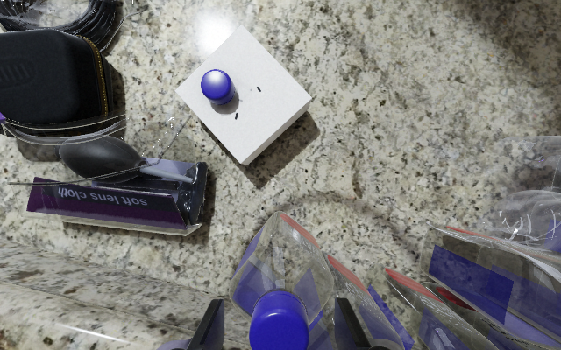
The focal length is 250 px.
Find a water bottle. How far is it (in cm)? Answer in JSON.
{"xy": [507, 289], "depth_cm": 18.2}
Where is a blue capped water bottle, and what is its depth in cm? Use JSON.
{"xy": [281, 251], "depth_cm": 16.5}
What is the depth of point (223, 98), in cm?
24.1
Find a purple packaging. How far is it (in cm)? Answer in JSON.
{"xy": [84, 185], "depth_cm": 23.2}
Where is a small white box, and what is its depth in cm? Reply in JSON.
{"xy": [258, 101], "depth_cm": 25.7}
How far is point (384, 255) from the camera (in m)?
0.30
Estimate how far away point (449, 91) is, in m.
0.30
